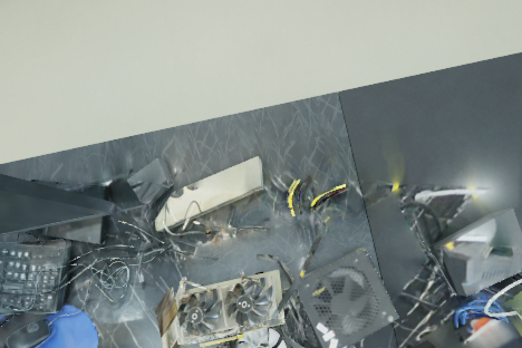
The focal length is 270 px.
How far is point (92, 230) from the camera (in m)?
0.68
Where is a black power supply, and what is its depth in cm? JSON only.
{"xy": [335, 293], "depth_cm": 51.4}
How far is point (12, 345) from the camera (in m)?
0.62
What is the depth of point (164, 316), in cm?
55.2
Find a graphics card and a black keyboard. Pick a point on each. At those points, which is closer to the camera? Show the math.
Graphics card: at (258, 296), depth ≈ 52.0 cm
Black keyboard: at (8, 262), depth ≈ 67.3 cm
Comparison: 52.0 < 67.3
Answer: graphics card
